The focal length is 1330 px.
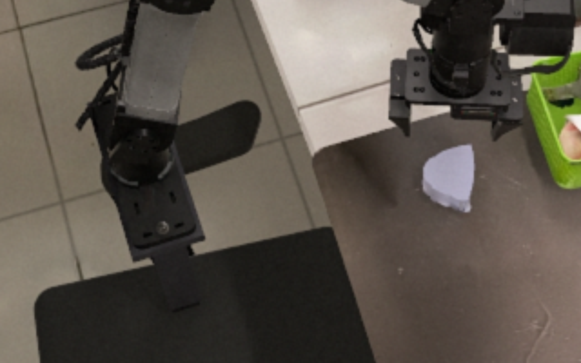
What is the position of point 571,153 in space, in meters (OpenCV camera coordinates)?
(0.305, -0.030, 1.436)

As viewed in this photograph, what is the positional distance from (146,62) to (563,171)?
1.526 ft

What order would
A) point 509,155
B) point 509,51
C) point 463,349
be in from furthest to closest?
point 509,155 > point 463,349 > point 509,51

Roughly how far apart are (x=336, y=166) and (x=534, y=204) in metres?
0.222

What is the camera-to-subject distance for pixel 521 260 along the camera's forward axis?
4.622 ft

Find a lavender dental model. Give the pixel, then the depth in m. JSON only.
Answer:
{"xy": [447, 167], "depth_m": 1.438}

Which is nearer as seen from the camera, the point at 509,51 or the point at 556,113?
the point at 509,51

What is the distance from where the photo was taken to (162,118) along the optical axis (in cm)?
134.1

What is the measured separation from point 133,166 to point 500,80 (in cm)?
40.2

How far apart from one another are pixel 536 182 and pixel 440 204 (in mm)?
110

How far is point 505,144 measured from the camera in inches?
58.34

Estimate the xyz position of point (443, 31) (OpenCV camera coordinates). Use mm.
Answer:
(140, -137, 1208)

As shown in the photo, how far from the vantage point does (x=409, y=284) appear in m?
1.404

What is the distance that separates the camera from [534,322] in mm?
1372

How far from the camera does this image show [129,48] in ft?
4.214

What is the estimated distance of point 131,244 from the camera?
4.714ft

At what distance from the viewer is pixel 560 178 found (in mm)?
1431
